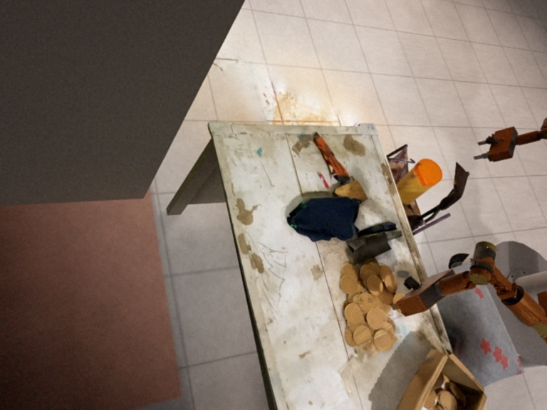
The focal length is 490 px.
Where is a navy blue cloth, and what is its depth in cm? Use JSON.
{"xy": [336, 213], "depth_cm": 140.6}
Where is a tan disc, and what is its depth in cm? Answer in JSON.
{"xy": [350, 313], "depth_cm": 132.2}
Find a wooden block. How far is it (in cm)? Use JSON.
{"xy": [360, 194], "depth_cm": 149.0}
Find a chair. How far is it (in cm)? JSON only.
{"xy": [459, 186], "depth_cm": 177.0}
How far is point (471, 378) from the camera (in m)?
1.30
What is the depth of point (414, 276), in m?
1.48
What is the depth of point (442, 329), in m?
1.45
